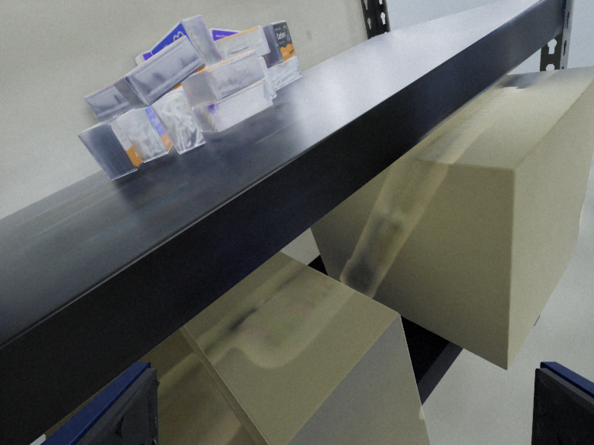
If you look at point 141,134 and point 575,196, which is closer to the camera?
point 141,134

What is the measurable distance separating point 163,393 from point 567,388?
0.299m

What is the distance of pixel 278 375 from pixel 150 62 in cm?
32.8

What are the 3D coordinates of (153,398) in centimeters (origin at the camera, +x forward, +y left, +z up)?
(7.0, 3.2, -4.0)

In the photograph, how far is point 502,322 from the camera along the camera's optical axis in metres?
0.378

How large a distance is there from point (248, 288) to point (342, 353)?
13.0 centimetres

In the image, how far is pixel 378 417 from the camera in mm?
257

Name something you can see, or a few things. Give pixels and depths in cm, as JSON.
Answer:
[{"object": "white box", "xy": [222, 110], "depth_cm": 36.9}, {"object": "whitish box", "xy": [174, 120], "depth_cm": 33.6}]

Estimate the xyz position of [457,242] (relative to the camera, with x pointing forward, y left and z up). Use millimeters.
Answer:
(359, -186, -23)

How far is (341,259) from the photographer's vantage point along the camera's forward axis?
59.2 cm

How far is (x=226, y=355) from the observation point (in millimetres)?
260

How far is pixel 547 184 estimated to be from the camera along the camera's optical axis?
33.8cm

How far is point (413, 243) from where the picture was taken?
416 mm

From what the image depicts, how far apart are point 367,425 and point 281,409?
8.6 centimetres

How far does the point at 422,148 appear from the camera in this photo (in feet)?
1.164

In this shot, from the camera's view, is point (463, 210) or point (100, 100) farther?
point (100, 100)

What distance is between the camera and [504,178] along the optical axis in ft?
0.910

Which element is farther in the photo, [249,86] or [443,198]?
[249,86]
